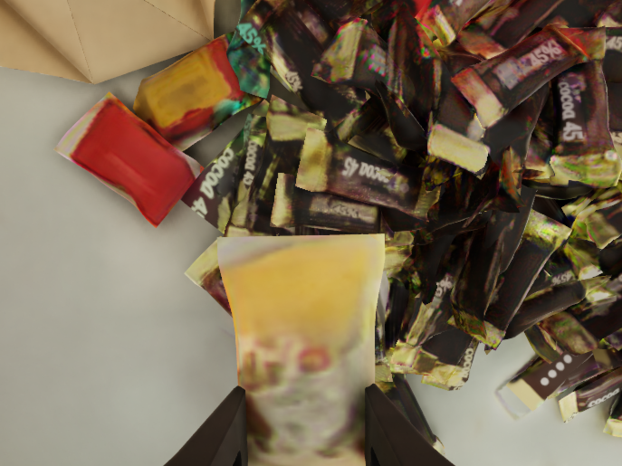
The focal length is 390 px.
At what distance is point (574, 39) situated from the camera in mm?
174

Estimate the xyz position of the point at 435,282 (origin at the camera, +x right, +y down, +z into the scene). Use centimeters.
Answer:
(6.4, 2.5, 20.0)

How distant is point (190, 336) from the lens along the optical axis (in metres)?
0.21

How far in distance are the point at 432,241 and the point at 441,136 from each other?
0.201 ft

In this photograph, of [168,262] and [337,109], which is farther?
[168,262]

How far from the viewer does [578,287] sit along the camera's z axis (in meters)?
0.20

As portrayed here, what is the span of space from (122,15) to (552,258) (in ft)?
0.75

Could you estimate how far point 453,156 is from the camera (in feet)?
0.52

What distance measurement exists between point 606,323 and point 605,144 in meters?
0.09

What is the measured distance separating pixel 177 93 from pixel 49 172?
0.243 ft

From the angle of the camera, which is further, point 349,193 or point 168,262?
point 168,262

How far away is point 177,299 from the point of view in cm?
20.3

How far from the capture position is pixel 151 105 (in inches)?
7.39

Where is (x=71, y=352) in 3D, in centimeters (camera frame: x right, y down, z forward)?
(-12.0, 6.0, 19.8)

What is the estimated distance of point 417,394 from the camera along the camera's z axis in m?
0.23

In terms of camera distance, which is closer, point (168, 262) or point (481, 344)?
point (168, 262)

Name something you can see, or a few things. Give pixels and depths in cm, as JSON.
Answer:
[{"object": "teal packet", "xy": [258, 78], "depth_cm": 18.7}, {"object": "small red packet", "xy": [110, 146], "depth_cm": 18.3}, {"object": "yellow cream packet", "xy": [302, 372], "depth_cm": 9.3}]

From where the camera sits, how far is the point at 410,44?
0.16m
